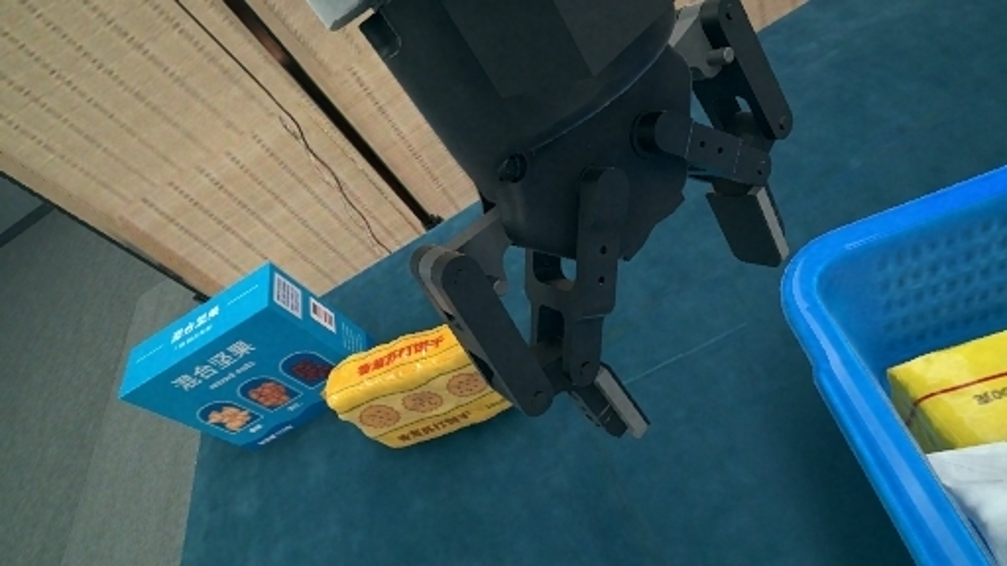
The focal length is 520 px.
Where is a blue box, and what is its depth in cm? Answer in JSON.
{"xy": [260, 333], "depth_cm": 41.3}
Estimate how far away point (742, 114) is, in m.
0.203
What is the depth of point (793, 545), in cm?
28.9
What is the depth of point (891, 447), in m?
0.207
